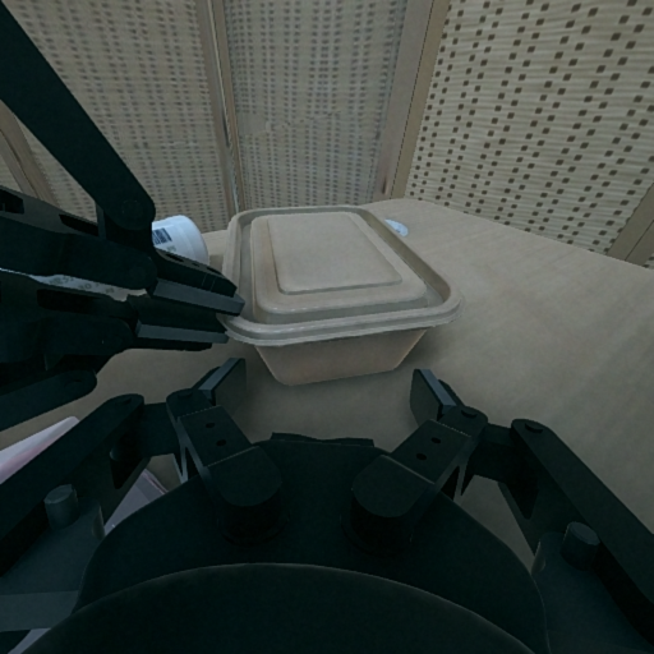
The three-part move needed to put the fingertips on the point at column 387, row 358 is 3 centimetres right, 0 centimetres up and 1 centimetre forward.
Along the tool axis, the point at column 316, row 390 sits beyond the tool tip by 1 centimetre.
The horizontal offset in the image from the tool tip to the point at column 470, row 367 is 9 centimetres right.
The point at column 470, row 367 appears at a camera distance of 19 centimetres.
